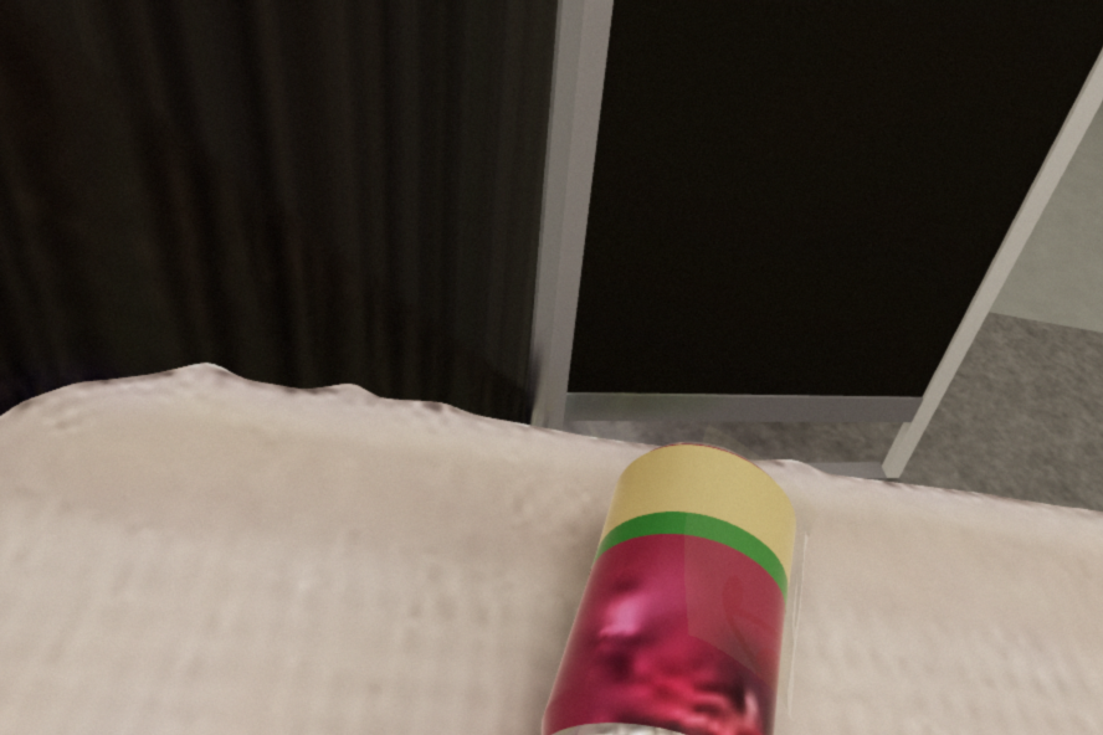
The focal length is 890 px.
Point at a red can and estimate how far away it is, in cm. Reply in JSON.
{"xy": [647, 662], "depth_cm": 18.9}
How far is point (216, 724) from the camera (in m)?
0.212
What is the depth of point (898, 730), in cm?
24.8
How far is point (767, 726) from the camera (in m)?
0.193
